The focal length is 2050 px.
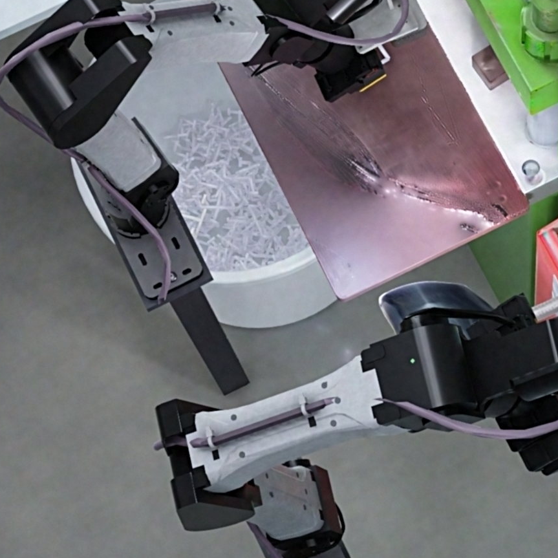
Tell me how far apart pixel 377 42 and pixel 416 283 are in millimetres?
249

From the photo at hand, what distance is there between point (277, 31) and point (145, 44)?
0.186 m

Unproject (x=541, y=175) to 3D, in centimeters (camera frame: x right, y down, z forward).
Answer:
(28.5, -11.2, 222.4)

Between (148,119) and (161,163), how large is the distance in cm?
86.5

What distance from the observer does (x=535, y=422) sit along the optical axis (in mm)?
1751

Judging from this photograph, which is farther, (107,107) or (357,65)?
(357,65)

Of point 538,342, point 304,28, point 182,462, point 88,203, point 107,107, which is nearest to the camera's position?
point 538,342

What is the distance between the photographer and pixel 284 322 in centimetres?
296.7

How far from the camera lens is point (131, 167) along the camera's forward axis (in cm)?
207.0

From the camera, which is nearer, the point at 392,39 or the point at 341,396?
the point at 341,396

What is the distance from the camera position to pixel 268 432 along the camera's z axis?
65.32 inches

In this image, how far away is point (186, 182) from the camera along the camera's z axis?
2.991m

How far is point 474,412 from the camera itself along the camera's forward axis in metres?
1.630

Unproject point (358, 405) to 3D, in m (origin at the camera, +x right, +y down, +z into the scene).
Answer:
(0.063, 0.101, 1.626)

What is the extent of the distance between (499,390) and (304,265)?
102.5 cm

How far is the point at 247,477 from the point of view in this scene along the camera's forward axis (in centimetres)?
170.1

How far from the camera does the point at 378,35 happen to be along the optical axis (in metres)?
2.143

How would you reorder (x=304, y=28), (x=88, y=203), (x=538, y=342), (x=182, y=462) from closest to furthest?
(x=538, y=342) → (x=182, y=462) → (x=304, y=28) → (x=88, y=203)

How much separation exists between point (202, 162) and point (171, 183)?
3.037 ft

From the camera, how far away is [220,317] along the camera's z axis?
294.9cm

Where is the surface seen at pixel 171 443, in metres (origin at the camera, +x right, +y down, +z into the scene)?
(-0.090, 0.138, 1.723)

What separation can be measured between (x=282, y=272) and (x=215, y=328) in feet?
0.388

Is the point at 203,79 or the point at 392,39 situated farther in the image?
the point at 203,79
